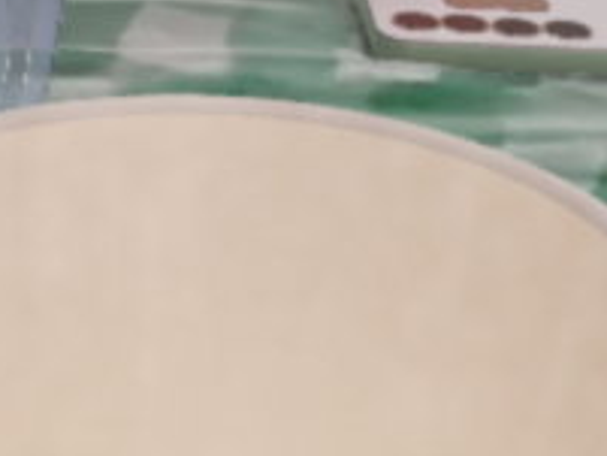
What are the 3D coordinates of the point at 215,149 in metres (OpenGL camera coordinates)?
(-0.010, 0.009, -0.210)

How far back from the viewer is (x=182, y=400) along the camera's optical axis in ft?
0.72

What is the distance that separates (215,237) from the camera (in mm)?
213

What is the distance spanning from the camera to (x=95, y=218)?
0.21 meters

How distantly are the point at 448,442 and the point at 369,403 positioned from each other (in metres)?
0.01

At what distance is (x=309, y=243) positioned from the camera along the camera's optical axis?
213 mm

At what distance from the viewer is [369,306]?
0.21m

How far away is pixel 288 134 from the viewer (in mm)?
209

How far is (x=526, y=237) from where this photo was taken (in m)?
0.20

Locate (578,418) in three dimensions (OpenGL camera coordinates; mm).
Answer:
(29, -20, -192)

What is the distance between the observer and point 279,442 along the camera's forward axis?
0.729 ft

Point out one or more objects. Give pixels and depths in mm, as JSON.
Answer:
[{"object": "white rectangular slab", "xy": [542, 37], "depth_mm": 532}]
